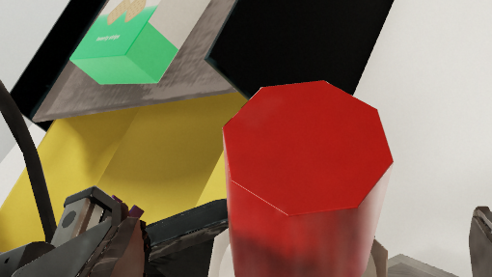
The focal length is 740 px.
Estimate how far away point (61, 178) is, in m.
0.469
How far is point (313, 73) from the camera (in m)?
0.348
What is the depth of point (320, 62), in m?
0.352
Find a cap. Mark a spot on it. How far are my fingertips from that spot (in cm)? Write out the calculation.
Where the fingertips would meet: pixel (299, 224), depth ~ 10.7 cm
Cap: pixel (282, 154), depth ~ 9.9 cm
Forward = object depth - fingertip depth = 9.9 - 10.7 = -0.8 cm
Right of the fingertips ~ -0.3 cm
Down from the fingertips ~ -1.0 cm
Total distance = sqrt(forward**2 + right**2 + down**2) = sqrt((-0.8)**2 + (-0.3)**2 + (-1.0)**2) = 1.3 cm
